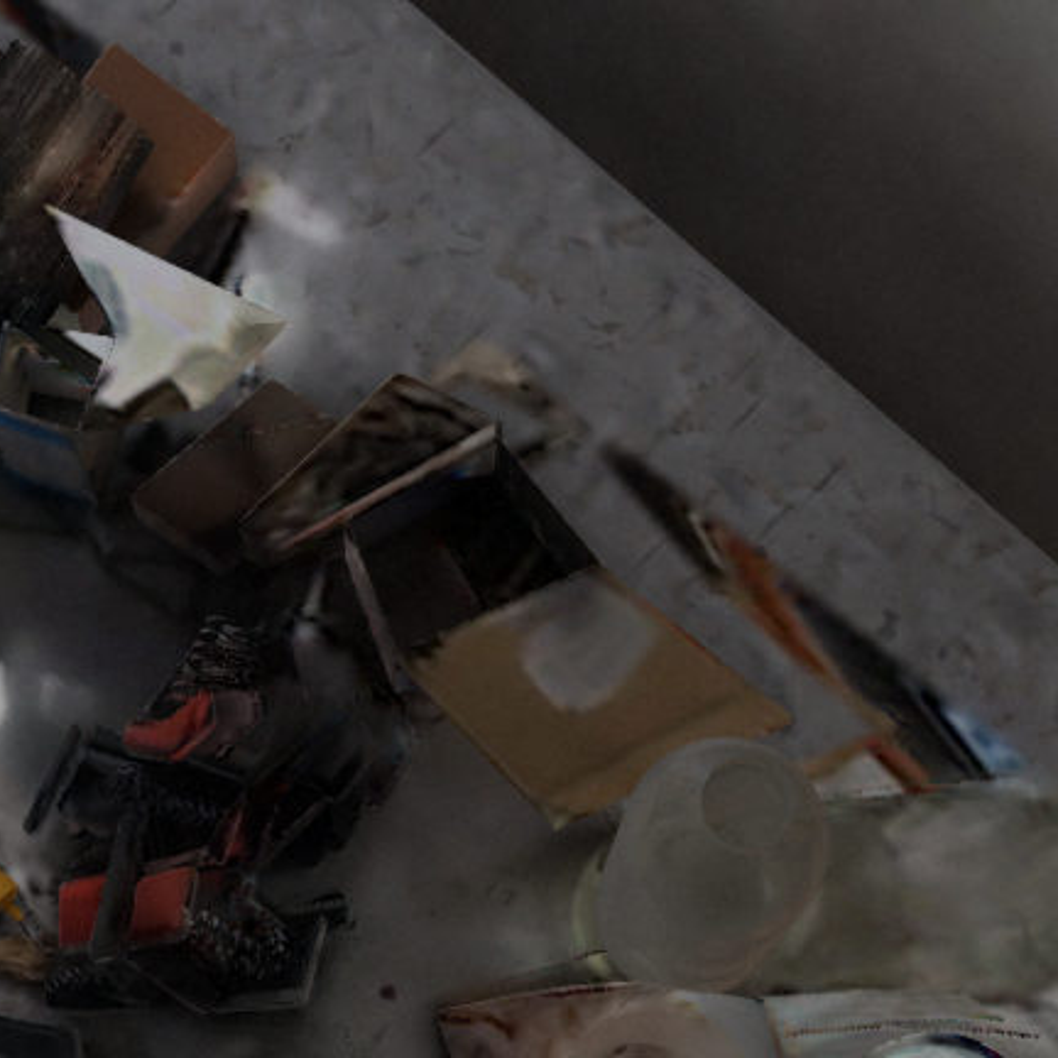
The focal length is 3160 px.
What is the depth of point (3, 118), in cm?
110.2
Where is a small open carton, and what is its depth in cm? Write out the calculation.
Pixel: (434, 544)
Opposite edges: (450, 717), (599, 565)
Size in the image = √((599 - 450)² + (717 - 565)²) = 213 px
Real size ≈ 7.5 cm
Distance = focal length · real size / size in the image = 3160 · 7.5 / 213 = 111.3 cm
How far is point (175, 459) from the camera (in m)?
1.132
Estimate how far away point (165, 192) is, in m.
1.149
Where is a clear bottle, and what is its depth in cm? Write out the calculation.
Pixel: (733, 843)
Opposite edges: (617, 832), (807, 904)
Size in the image = √((807 - 617)² + (904 - 832)²) = 203 px
Real size ≈ 6.4 cm
Distance = focal length · real size / size in the image = 3160 · 6.4 / 203 = 99.6 cm
